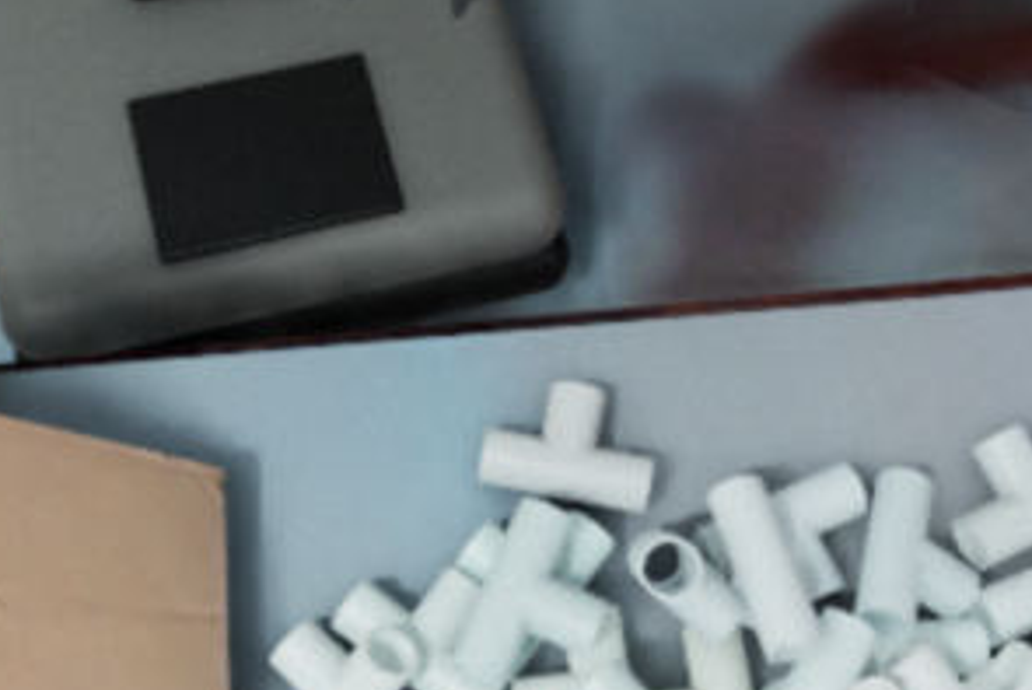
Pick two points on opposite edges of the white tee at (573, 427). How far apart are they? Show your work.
True size ≈ 4.9 cm
Endpoints: (560, 496), (581, 385)
Apparent size = √((581 − 560)² + (496 − 385)²) = 113 px
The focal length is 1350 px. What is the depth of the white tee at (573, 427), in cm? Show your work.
Depth = focal length × true size ÷ apparent size = 1350 × 4.9 ÷ 113 = 58.5 cm
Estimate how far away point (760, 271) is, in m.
1.304
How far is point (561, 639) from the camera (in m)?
0.527
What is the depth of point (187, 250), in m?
1.065
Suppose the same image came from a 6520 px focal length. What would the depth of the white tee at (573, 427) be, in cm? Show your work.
Depth = focal length × true size ÷ apparent size = 6520 × 4.9 ÷ 113 = 282.7 cm
